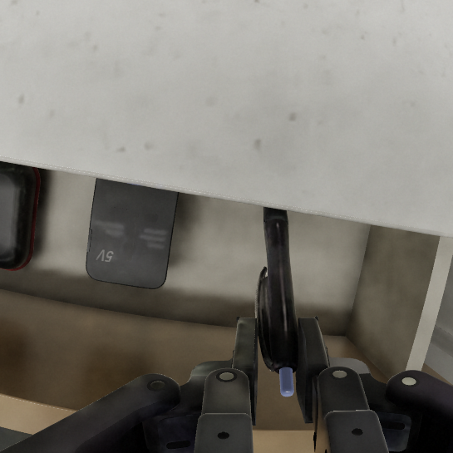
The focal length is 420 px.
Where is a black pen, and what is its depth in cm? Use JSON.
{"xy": [272, 297], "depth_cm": 15.9}
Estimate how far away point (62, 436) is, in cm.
7.5
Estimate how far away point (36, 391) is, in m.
0.150
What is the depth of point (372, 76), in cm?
12.1
